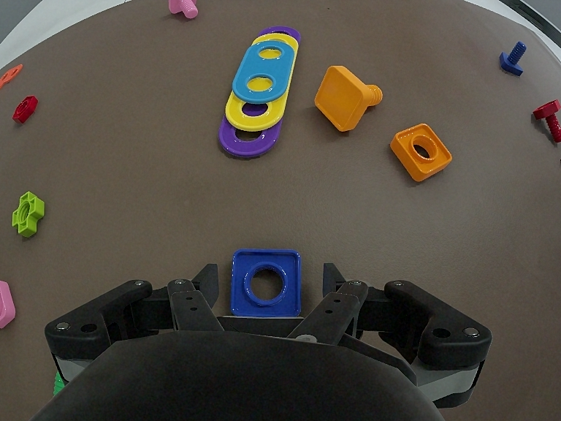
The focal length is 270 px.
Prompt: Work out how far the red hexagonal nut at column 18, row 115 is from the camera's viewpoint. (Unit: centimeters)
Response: The depth is 23.9 cm.

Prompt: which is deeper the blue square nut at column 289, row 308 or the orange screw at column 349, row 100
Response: The orange screw is deeper.

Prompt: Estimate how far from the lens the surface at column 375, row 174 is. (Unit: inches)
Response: Approximately 8.0 in.

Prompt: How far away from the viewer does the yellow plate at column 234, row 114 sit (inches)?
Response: Estimated at 8.5 in.

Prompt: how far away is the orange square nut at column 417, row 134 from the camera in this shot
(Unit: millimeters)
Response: 208 mm.

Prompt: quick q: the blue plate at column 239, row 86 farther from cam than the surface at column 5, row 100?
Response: no

